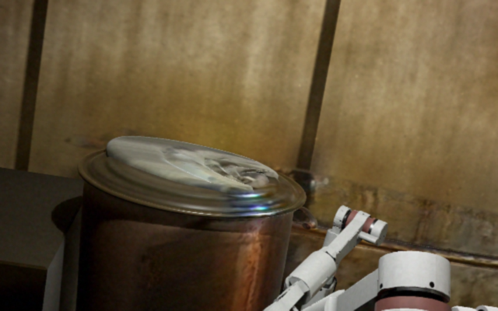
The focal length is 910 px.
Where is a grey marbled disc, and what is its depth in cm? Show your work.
Position in the image: (183, 166)
Opposite edges: (106, 146), (269, 181)
Span in pixels = √((269 − 106)² + (181 − 146)²) = 167 px
Real span ≈ 30.8 cm
Depth = focal length × real span ÷ span in pixels = 910 × 30.8 ÷ 167 = 167.8 cm
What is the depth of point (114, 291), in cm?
152.8
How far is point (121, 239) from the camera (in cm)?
150.7
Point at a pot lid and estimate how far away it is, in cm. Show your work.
Position in the image: (239, 205)
Opposite edges: (77, 173), (304, 202)
Span in pixels = √((304 − 77)² + (202 − 173)²) = 229 px
Real span ≈ 40.0 cm
Depth = focal length × real span ÷ span in pixels = 910 × 40.0 ÷ 229 = 159.0 cm
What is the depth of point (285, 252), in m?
1.626
